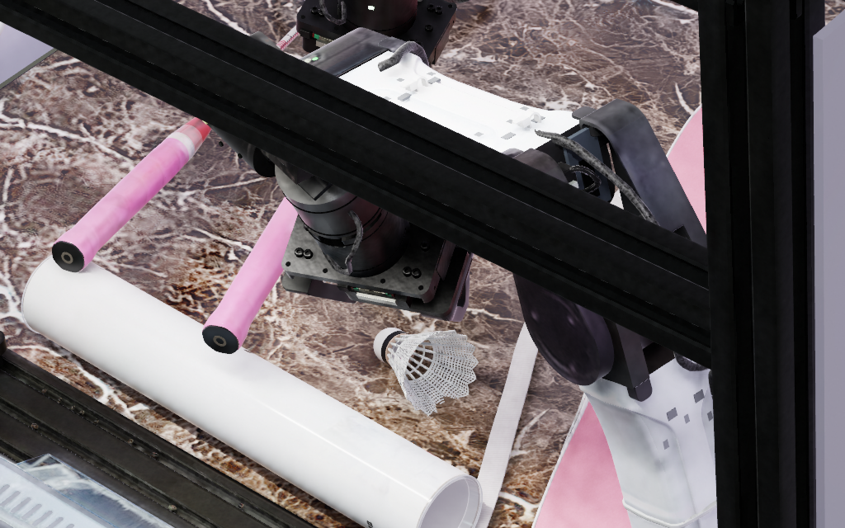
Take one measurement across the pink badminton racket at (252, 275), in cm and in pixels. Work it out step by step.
Physical size ≈ 2.6 cm
Opposite edges: (241, 268), (272, 287)
Apparent size = √((272 − 241)² + (287 − 268)²) = 36 px
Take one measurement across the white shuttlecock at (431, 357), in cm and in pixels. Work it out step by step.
Physical size ≈ 5.7 cm
Opposite edges: (398, 381), (464, 334)
Apparent size = √((464 − 398)² + (381 − 334)²) = 81 px
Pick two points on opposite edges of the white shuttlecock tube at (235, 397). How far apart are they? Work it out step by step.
Physical size ≈ 6.4 cm
Opposite edges: (213, 436), (259, 356)
Apparent size = √((259 − 213)² + (436 − 356)²) = 92 px
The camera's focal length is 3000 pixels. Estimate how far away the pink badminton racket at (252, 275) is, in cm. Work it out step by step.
Depth = focal length × physical size ÷ apparent size = 3000 × 2.6 ÷ 36 = 216.7 cm
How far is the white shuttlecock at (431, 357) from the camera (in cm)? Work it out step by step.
Depth = focal length × physical size ÷ apparent size = 3000 × 5.7 ÷ 81 = 211.1 cm
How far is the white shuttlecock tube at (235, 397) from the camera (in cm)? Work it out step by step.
Depth = focal length × physical size ÷ apparent size = 3000 × 6.4 ÷ 92 = 208.7 cm
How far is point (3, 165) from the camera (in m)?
2.395
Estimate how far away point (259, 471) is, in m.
2.098
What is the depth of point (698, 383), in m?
1.629
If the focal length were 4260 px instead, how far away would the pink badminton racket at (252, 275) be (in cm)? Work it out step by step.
Depth = focal length × physical size ÷ apparent size = 4260 × 2.6 ÷ 36 = 307.7 cm
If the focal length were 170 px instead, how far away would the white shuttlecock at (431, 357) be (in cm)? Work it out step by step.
Depth = focal length × physical size ÷ apparent size = 170 × 5.7 ÷ 81 = 12.0 cm
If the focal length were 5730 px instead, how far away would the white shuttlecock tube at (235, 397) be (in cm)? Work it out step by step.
Depth = focal length × physical size ÷ apparent size = 5730 × 6.4 ÷ 92 = 398.6 cm
